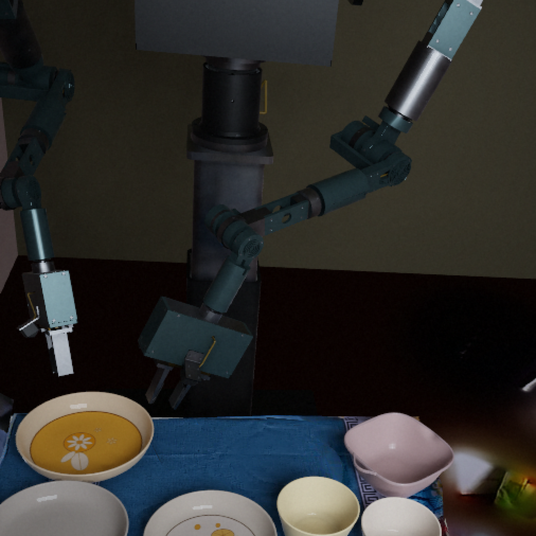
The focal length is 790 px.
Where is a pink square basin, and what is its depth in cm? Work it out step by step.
Location: (398, 439)
Edge pixels: (365, 421), (428, 485)
Size in pixels = √((428 − 365)² + (485 − 421)²) = 90 px
Physical size ≈ 14.8 cm
Distance from the camera = focal length × physical size ÷ size in pixels = 790 × 14.8 ÷ 90 = 129.9 cm
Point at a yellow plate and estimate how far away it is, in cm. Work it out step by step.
Location: (95, 446)
Edge pixels: (16, 437), (152, 437)
Size in pixels = 152 − 16 = 136 px
Physical size ≈ 20.3 cm
Distance from the camera = focal length × physical size ÷ size in pixels = 790 × 20.3 ÷ 136 = 117.9 cm
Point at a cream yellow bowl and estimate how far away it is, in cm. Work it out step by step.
Location: (299, 504)
Edge pixels: (281, 524), (359, 502)
Size in pixels = √((359 − 281)² + (524 − 502)²) = 81 px
Physical size ≈ 11.7 cm
Distance from the camera = focal length × physical size ÷ size in pixels = 790 × 11.7 ÷ 81 = 114.1 cm
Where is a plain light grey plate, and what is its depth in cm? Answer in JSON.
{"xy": [92, 528], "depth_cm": 111.3}
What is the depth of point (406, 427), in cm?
132.5
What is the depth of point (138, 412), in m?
1.306
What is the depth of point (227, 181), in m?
1.402
